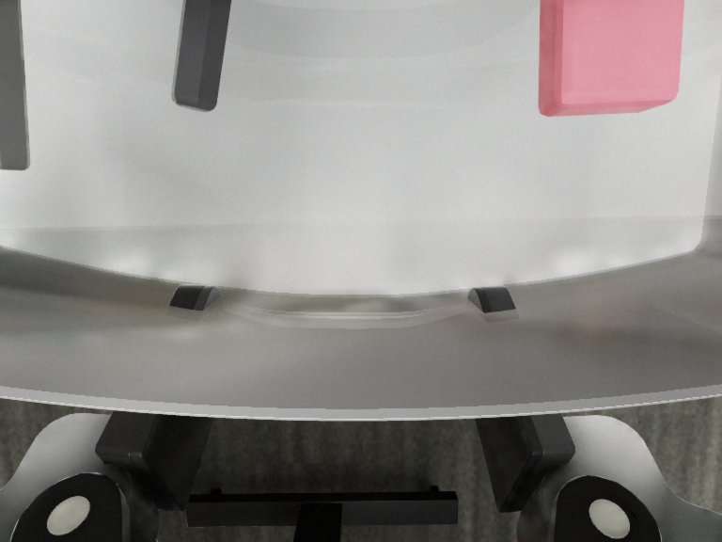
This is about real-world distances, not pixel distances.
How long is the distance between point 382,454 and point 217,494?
0.37 metres

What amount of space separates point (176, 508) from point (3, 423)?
127.4cm

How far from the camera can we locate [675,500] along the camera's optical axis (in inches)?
2.38

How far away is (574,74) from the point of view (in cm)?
8.0

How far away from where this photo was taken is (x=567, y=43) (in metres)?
0.08

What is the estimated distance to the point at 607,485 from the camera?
0.198ft

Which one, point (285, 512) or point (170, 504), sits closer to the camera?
point (170, 504)

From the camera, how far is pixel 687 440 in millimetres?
1030

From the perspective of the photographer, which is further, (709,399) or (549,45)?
(709,399)

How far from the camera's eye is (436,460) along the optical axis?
1.04 metres

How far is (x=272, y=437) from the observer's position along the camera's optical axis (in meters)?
1.03

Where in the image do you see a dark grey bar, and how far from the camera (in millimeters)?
[195,57], 83 millimeters

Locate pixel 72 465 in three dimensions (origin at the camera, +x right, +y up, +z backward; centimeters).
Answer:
(-4.1, -2.7, -6.4)

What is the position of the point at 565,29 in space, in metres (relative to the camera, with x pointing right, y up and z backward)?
(0.036, 0.042, -0.079)

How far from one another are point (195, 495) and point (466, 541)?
2.090 ft

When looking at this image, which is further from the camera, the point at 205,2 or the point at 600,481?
the point at 205,2

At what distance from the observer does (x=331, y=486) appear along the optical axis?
105.2cm
